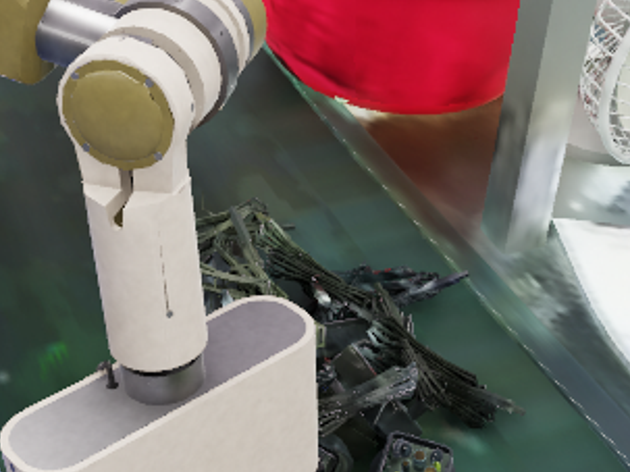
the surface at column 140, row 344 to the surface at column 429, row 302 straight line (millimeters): 553
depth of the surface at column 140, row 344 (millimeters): 535
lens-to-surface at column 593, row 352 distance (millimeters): 1025
